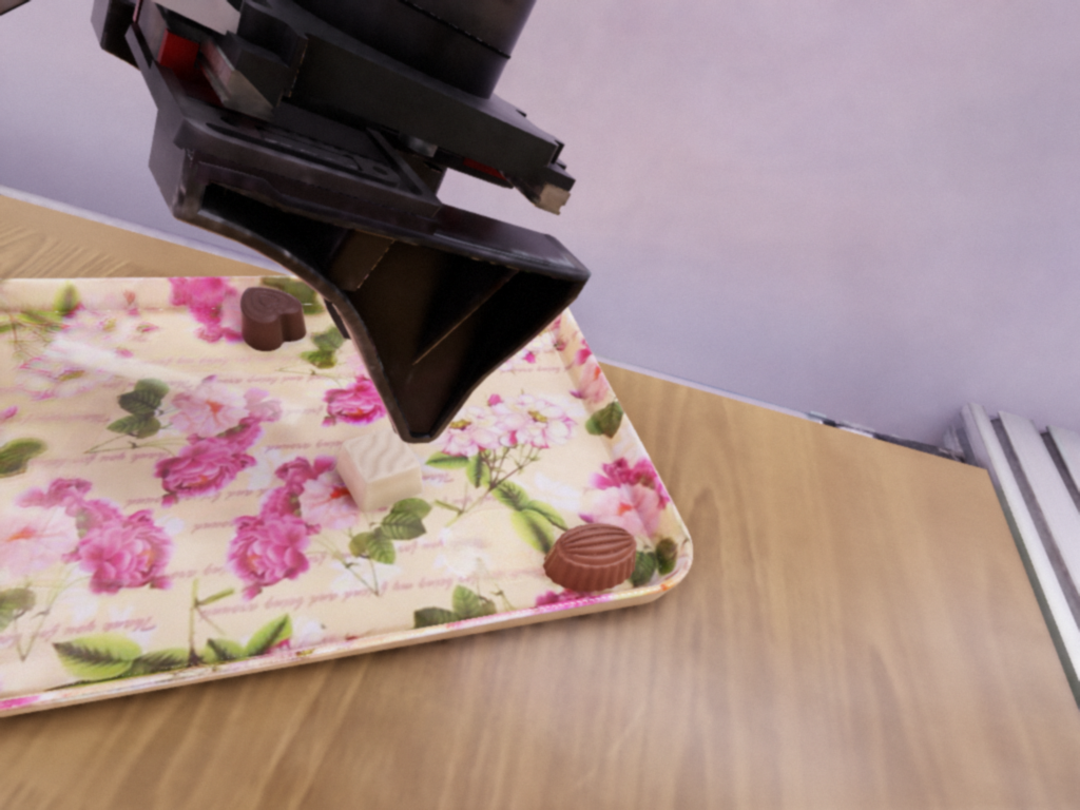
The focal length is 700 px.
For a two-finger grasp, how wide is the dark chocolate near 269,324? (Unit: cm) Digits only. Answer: 2.9
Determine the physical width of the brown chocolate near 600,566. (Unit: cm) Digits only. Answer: 3.6
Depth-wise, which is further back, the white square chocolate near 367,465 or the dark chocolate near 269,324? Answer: dark chocolate
